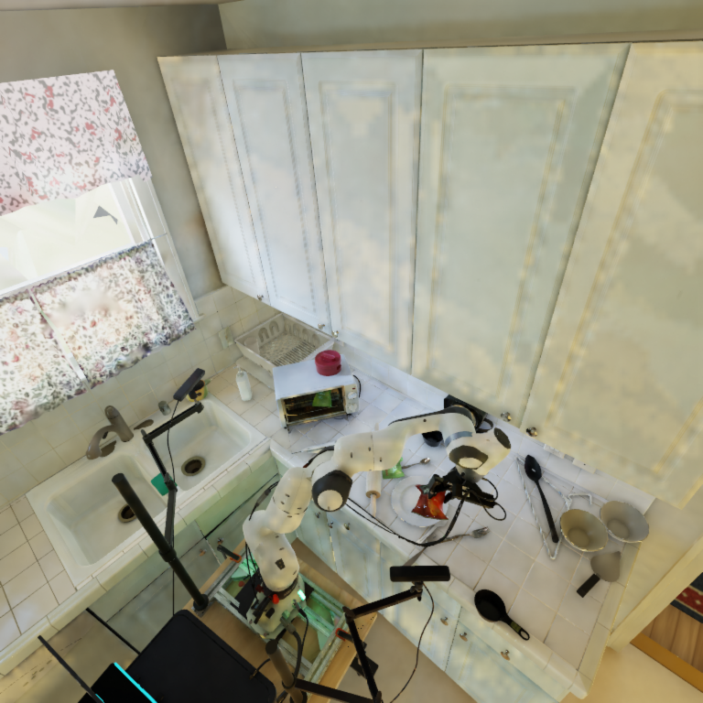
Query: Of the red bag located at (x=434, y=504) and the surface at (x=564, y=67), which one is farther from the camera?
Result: The red bag located at (x=434, y=504).
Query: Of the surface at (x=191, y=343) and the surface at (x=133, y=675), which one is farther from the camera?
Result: The surface at (x=191, y=343).
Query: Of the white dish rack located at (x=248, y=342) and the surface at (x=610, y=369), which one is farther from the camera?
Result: The white dish rack located at (x=248, y=342).
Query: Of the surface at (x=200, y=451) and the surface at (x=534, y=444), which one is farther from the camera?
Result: The surface at (x=200, y=451).
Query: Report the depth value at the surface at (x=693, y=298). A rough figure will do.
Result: 0.8 m.
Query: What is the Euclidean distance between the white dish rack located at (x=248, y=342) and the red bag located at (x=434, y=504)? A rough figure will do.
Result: 1.4 m.
